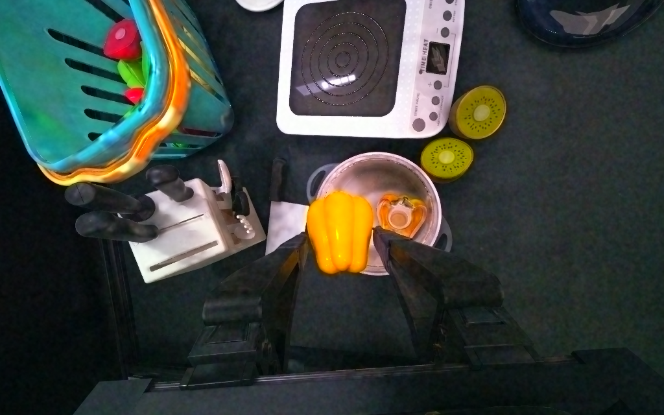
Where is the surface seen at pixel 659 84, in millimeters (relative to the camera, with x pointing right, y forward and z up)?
(288, 184, 108)

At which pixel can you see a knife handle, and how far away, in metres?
(97, 229), 0.119 metres

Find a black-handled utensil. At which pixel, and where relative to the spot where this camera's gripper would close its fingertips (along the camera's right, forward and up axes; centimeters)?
(124, 206), offset (-15.1, -0.6, 2.0)

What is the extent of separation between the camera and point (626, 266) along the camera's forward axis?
19.9 cm

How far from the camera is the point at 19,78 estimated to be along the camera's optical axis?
207mm

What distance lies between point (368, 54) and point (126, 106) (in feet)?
1.048

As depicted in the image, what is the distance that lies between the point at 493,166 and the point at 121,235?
12.77 inches

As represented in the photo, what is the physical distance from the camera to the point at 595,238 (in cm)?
20.3

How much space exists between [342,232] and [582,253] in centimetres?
25.3

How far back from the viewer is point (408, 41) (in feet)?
0.653

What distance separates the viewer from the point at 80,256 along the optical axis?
0.326m

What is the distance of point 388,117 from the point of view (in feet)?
0.683

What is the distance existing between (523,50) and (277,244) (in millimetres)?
340

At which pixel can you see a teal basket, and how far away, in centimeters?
[27,76], 21.2 centimeters

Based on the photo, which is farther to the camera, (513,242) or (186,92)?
(513,242)

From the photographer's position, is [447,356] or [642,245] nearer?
[447,356]

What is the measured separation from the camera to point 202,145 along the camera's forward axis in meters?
0.299

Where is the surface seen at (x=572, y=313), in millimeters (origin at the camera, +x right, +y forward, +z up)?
(243, 212, -107)

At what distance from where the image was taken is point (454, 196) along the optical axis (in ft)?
0.753

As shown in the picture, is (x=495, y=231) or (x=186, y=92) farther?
(x=495, y=231)
